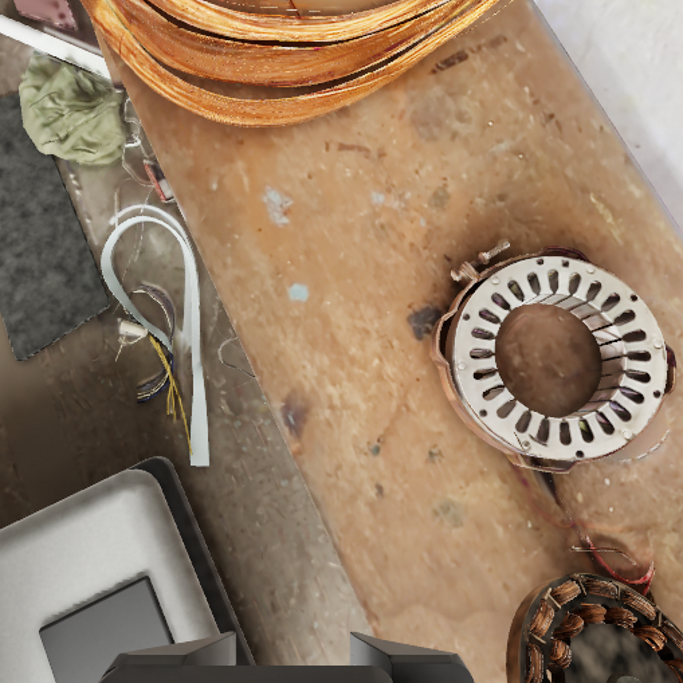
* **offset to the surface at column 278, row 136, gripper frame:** Left 0.015 m, up 0.308 m, forward 0.162 m.
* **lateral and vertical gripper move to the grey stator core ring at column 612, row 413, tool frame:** Right 0.206 m, up 0.088 m.
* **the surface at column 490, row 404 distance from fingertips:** 0.198 m.
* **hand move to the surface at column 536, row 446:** Right 0.156 m, up 0.067 m, forward 0.114 m.
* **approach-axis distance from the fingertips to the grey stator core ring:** 0.113 m.
